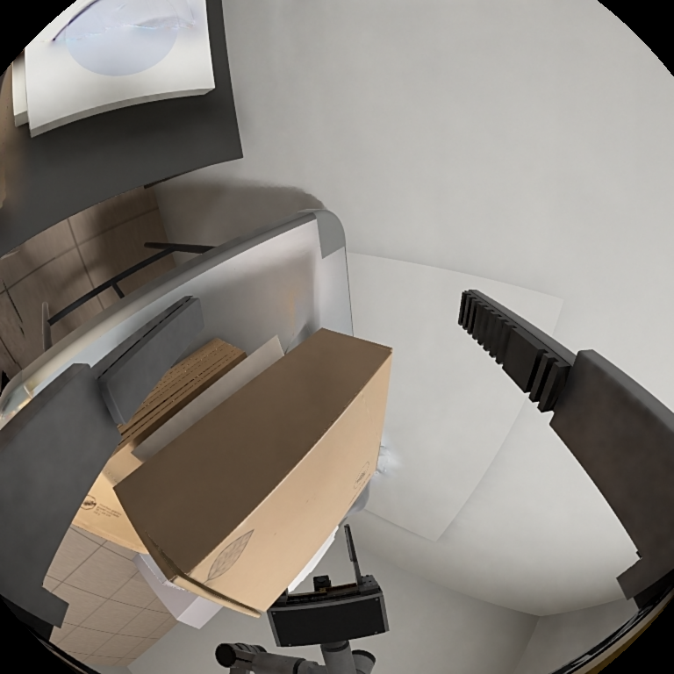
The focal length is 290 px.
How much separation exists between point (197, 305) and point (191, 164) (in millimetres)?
577

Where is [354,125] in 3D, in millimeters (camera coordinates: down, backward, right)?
(-370, -422, 32)

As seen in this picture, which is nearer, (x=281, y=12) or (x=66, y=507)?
(x=66, y=507)

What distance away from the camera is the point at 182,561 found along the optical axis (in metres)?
0.106

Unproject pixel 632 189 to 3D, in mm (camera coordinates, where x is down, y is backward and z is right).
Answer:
(-207, -220, 413)

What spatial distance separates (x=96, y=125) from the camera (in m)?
0.288

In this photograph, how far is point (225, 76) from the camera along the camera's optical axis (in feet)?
1.441

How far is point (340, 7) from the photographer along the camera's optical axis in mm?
275

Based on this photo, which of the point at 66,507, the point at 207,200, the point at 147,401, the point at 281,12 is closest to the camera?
the point at 66,507

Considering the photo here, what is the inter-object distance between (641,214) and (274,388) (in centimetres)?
53.2

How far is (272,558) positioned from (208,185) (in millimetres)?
884

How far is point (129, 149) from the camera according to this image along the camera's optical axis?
0.362 meters

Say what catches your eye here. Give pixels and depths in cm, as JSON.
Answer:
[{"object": "brown cardboard carton", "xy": [254, 478], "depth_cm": 15.8}]

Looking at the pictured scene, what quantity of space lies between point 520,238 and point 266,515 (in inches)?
18.80

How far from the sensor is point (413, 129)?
0.375 m

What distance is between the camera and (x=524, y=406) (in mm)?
530

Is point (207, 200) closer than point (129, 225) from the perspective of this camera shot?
Yes

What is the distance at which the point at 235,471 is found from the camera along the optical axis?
162 mm
